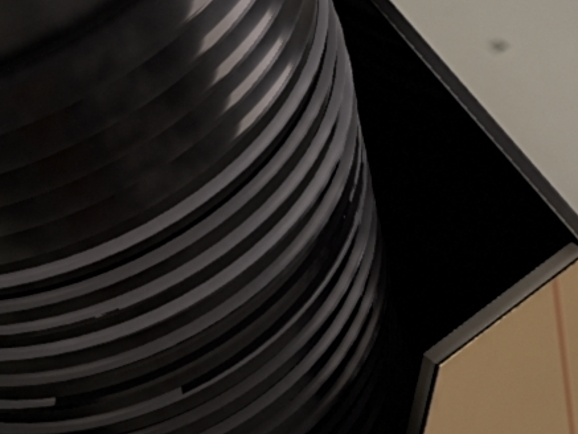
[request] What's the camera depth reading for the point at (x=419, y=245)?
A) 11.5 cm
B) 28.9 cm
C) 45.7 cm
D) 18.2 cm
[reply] B
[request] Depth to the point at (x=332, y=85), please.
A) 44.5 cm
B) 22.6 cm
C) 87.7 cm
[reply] B
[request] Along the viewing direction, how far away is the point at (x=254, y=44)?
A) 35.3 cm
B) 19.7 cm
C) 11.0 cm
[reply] B
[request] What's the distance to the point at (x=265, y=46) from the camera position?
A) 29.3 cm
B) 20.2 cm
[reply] B
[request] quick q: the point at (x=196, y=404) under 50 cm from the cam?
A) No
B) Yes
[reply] B
